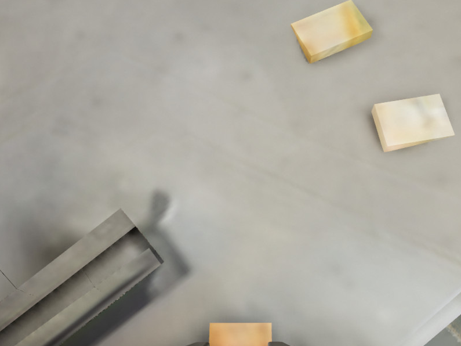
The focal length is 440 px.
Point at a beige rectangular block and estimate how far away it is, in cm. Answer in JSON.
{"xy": [328, 23], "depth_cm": 12.1}
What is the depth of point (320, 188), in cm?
10.7
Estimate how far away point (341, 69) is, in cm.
12.2
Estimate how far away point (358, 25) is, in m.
0.121
